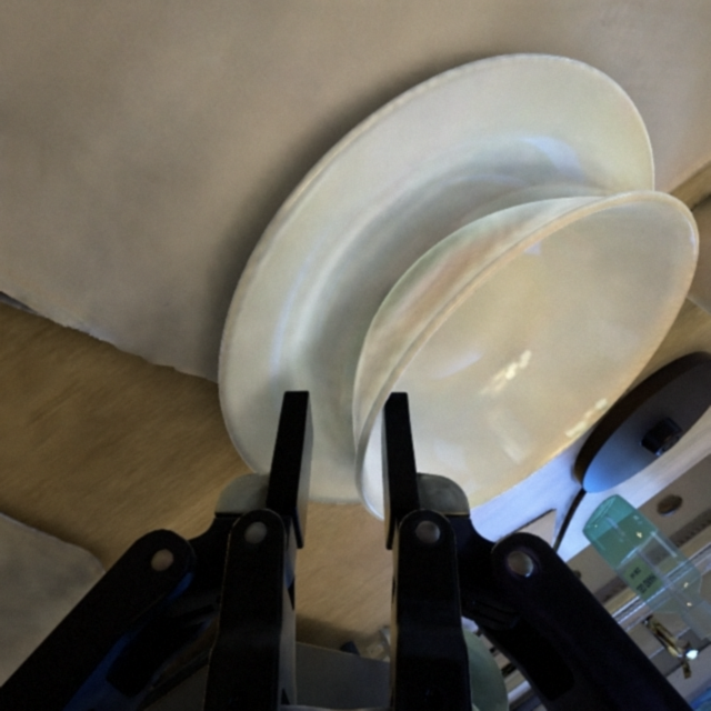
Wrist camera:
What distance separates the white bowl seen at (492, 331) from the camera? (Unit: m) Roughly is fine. Its depth is about 0.20 meters.
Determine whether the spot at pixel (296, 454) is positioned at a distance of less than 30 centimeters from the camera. yes
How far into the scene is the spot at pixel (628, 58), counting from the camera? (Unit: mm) 151 millimeters or so.
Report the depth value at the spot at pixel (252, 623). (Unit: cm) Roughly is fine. That's 8 centimeters.
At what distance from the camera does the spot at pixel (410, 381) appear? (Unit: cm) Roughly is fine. Estimated at 19 centimeters.
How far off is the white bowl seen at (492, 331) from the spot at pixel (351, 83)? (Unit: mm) About 117 millimeters.
